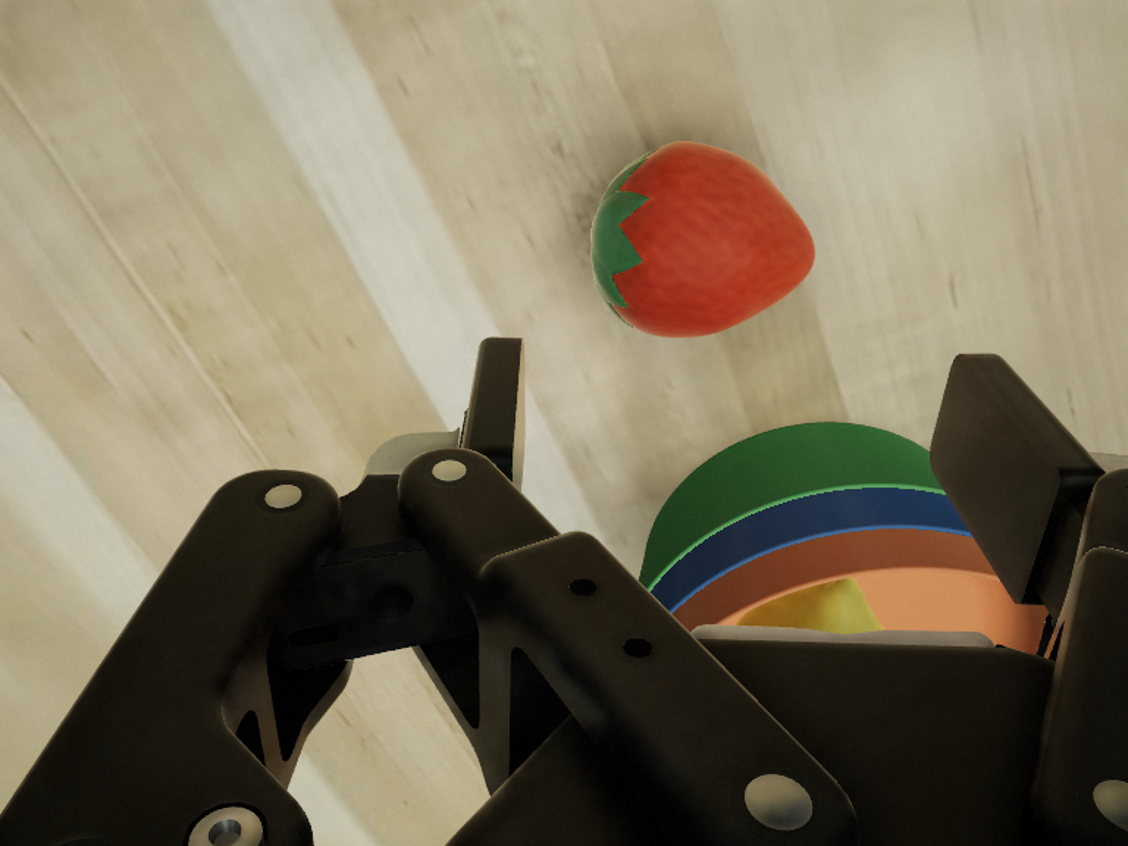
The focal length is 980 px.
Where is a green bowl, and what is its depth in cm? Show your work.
Position in the image: (799, 453)
Edges: (650, 530), (914, 443)
Size in pixels = sqrt((914 - 650)^2 + (530 - 443)^2) = 278 px
Real size: about 7.5 cm
Depth = focal length * real size / size in pixels = 980 * 7.5 / 278 = 26.4 cm
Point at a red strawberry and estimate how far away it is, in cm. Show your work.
Position in the image: (736, 247)
Edges: (602, 300), (775, 185)
Size in pixels = sqrt((775 - 602)^2 + (300 - 185)^2) = 208 px
Real size: about 4.5 cm
Depth = focal length * real size / size in pixels = 980 * 4.5 / 208 = 21.2 cm
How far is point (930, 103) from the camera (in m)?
0.23
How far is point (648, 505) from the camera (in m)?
0.29
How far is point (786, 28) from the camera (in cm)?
22.1
